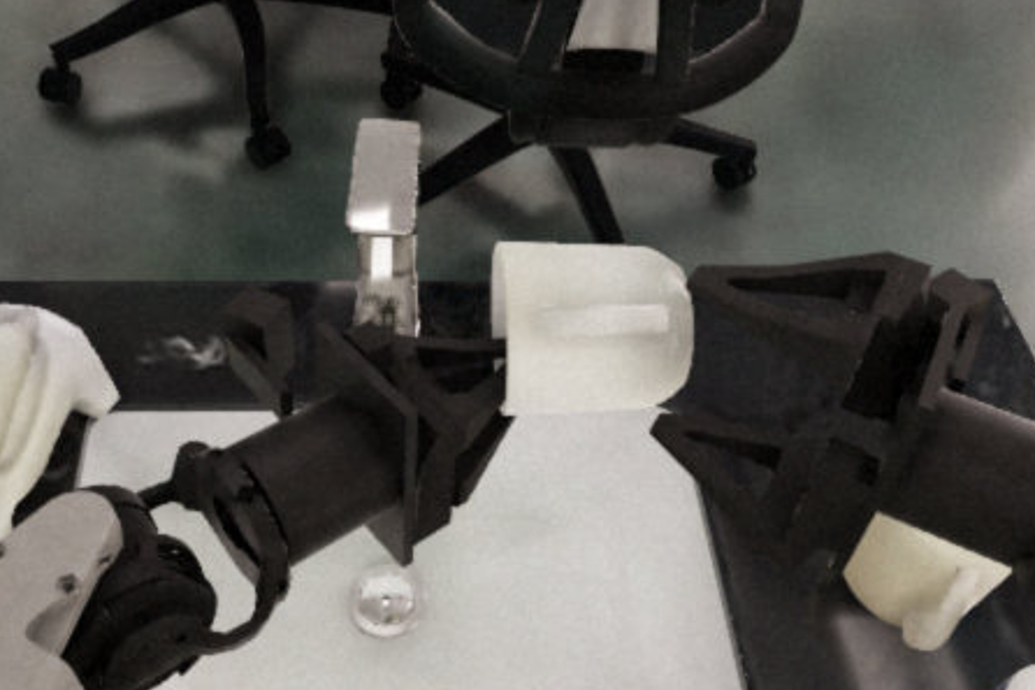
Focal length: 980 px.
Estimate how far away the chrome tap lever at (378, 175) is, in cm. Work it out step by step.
Actual size: about 3.9 cm
Opposite edges: (353, 173), (417, 180)
Apparent size = sqrt((417 - 353)^2 + (180 - 173)^2) = 64 px
Depth = focal length * actual size / apparent size = 980 * 3.9 / 64 = 59.7 cm
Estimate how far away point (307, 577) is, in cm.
78.8
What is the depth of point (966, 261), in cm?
159.4
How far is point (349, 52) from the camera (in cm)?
183.4
